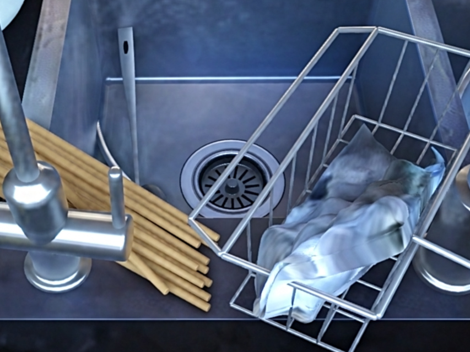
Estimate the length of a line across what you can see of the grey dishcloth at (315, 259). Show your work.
Real span ≈ 12.3 cm
Opposite edges: (261, 319), (407, 160)
Span in pixels = √((407 − 261)² + (319 − 160)²) = 216 px
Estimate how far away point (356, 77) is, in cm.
83.1
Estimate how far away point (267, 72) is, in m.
0.831
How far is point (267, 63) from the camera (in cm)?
81.9
